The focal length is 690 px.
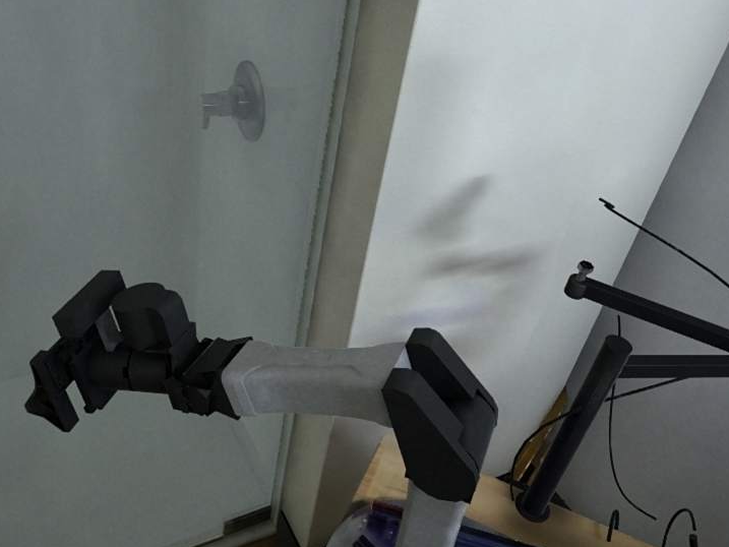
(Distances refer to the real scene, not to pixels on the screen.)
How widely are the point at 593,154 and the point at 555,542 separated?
0.680 metres

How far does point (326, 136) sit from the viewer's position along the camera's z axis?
1.181 metres

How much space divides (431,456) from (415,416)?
4.3 centimetres

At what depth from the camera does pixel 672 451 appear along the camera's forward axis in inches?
62.84

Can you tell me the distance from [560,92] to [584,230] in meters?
0.379

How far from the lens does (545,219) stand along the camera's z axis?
134.9 centimetres

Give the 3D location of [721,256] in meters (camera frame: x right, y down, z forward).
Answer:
(0.699, -0.035, 1.403)

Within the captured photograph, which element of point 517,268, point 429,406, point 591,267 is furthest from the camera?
point 517,268

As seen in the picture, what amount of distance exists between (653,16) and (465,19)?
0.394 metres

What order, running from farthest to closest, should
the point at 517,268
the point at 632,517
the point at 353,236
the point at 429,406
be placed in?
the point at 632,517 → the point at 517,268 → the point at 353,236 → the point at 429,406

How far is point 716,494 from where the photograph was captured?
1524 millimetres

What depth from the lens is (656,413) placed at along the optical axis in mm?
1612

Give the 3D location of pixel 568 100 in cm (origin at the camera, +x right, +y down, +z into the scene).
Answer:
(34.4, -29.4, 117.4)

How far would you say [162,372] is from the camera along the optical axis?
0.718 meters

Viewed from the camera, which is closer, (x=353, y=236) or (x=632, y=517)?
(x=353, y=236)

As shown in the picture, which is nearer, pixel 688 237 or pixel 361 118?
pixel 361 118

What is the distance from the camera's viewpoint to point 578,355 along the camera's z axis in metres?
1.773

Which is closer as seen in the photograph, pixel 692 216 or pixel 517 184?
pixel 517 184

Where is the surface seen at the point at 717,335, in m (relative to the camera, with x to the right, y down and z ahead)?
(0.485, 0.083, 0.988)

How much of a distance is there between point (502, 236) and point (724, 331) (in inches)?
16.82

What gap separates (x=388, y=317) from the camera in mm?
1288

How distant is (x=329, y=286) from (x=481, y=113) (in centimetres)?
42.5

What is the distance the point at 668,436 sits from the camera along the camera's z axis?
1.597m
